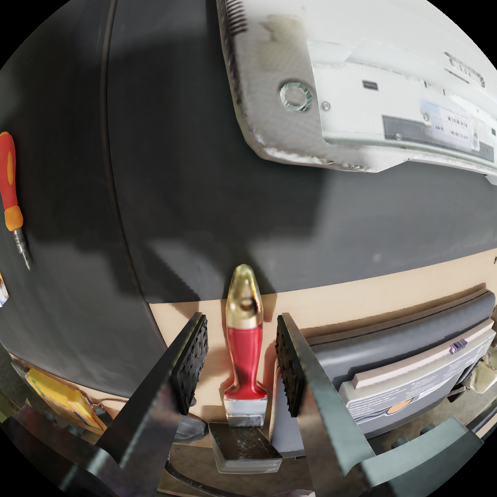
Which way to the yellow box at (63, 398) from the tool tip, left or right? left
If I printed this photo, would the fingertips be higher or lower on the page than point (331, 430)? higher
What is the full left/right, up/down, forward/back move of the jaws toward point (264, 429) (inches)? right by 0.9, then down by 7.3, then forward by 2.7
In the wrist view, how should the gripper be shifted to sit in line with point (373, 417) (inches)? right by 5.2, then down by 5.1
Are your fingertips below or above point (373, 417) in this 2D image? above
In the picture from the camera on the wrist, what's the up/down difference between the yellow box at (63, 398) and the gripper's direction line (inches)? down by 6.6
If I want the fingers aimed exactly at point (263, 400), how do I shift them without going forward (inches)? right by 0.6, then down by 3.3
